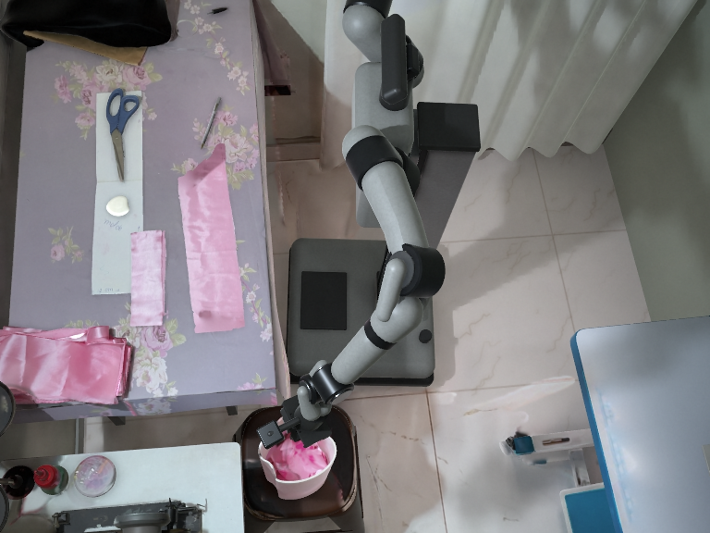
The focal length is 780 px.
Please report the distance between the lens and the folded pale pink satin strip at 142,266. Round it.
6ft

Give an estimate of the distance between the pale pink scrap bin at 313,485 and the wide pink satin strip at 202,227. Round it.
2ft

does the pale pink scrap bin at 313,485 sit further than 5ft away from the lens
Reply YES or NO.
YES

From the camera, how far is the wide pink satin strip at 202,227? Round it.
6ft

depth from camera for the spot at 443,9
Round it.
7ft

Is the spot at 396,149 or the blue handled scissors at 122,119 the nearer one?
The spot at 396,149

Distance of the spot at 73,472 from the lens? Round it.
6ft

If you measured from the camera, how much farther would the spot at 580,270 be than the spot at 42,278? Round it.
4ft

